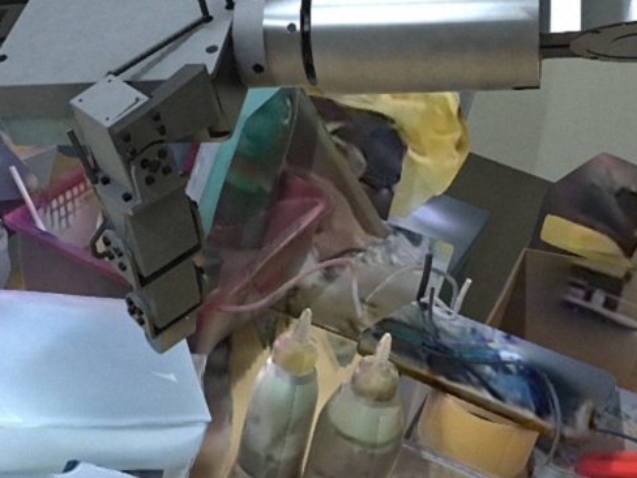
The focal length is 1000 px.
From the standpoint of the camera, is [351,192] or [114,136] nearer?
[114,136]

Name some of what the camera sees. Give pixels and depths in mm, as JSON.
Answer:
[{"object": "pale blue box", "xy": [75, 350], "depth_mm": 569}]

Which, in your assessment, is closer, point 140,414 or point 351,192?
point 140,414

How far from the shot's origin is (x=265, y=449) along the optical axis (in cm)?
62.3

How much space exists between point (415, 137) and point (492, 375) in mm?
945

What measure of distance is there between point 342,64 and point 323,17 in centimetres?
2.0

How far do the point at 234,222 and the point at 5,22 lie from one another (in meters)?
0.491

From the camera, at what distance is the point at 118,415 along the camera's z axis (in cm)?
52.7

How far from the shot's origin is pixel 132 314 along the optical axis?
0.447 metres

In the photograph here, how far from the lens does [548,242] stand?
1.892 m

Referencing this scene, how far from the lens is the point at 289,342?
60.2 centimetres

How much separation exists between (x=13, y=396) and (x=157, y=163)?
0.648 ft

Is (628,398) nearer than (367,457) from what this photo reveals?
No

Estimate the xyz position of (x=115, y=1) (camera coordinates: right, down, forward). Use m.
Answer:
(-0.088, -0.103, 0.437)

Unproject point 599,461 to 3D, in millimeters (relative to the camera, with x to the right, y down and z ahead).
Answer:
(204, 161, 725)

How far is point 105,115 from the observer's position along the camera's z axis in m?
0.370

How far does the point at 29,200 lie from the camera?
786mm

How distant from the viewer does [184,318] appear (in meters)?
0.461
